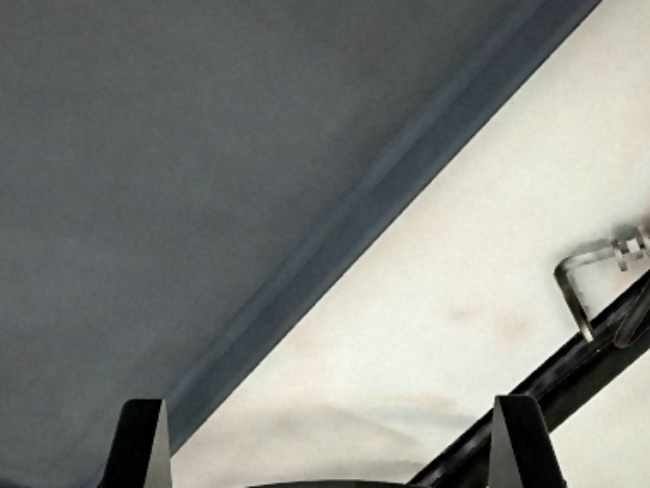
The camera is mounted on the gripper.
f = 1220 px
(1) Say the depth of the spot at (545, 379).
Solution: 50.5 centimeters
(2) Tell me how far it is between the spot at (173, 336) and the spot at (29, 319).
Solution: 5.4 centimeters
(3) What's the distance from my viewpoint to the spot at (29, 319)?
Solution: 45.0 centimeters
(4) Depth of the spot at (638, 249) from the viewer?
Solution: 44.6 centimeters
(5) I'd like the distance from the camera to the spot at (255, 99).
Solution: 39.1 centimeters
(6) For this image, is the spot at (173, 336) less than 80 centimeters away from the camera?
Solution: yes
